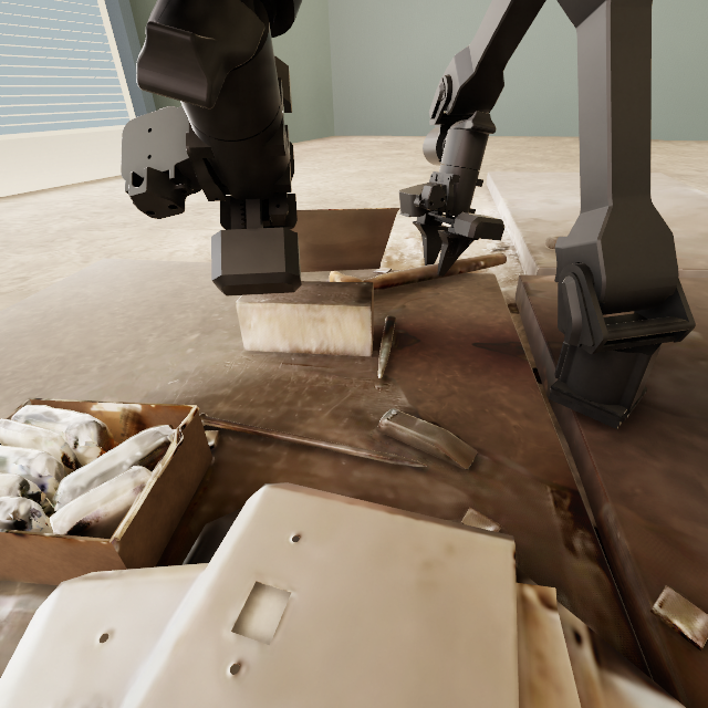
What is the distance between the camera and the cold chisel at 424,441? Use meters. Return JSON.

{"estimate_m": 0.34}

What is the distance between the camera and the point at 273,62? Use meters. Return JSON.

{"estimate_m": 0.22}

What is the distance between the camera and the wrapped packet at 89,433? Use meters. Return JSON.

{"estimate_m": 0.30}

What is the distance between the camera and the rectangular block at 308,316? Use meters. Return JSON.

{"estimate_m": 0.46}

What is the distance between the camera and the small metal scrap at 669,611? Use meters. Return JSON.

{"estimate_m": 0.23}

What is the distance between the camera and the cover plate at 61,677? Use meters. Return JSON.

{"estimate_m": 0.19}

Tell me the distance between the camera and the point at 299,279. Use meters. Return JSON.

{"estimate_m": 0.30}

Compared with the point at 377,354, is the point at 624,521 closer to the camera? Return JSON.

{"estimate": true}

